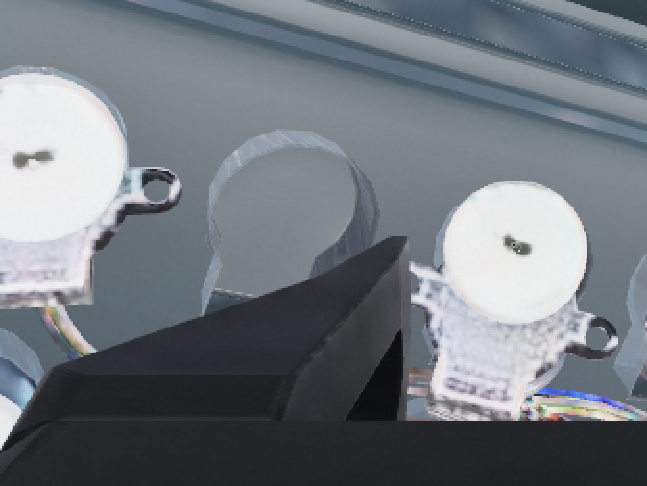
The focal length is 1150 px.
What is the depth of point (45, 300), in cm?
16.1
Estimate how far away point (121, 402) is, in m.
0.079
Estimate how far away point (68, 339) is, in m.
0.167
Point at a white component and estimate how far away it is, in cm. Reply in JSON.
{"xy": [27, 193], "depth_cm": 14.5}
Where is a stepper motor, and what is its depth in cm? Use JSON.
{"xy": [521, 304], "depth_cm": 17.2}
